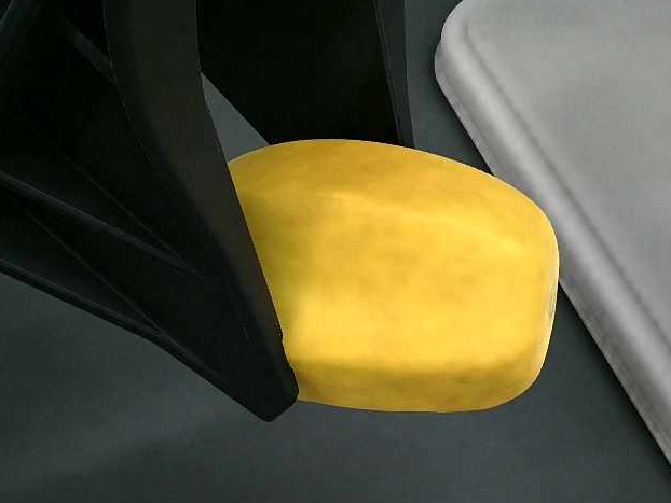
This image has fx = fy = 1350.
The range from the camera to the yellow fruit at pixel <389, 237> is 0.248 metres.
Between the surface at <470, 483> and the surface at <283, 36>, the one lying at greater depth is the surface at <470, 483>.
Comparing the surface at <660, 453> with the surface at <442, 186>, the nearer to the camera is the surface at <442, 186>.
In this image, the depth of the surface at <546, 332> is roughly 0.264 metres.
The straight-line distance between the surface at <358, 105> and the surface at <283, 36> is 0.022 metres.
The camera's distance to the surface at <396, 322> comes out to 0.251 metres.
The yellow fruit at pixel <389, 237> and the surface at <396, 322> sit about 0.016 metres from each other.
The depth of the surface at <358, 105> is 0.284 metres.
